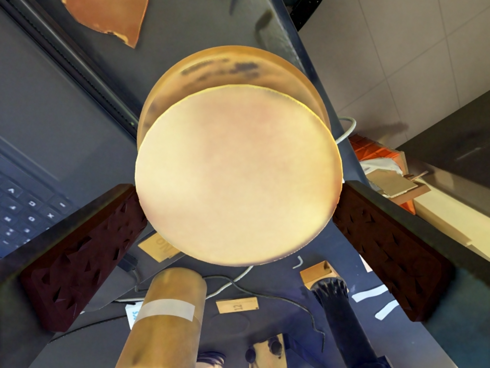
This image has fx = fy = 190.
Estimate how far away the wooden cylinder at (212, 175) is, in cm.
6.4
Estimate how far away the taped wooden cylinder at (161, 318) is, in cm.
23.0
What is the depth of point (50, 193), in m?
0.189
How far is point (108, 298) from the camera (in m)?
0.291
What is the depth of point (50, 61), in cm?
14.0
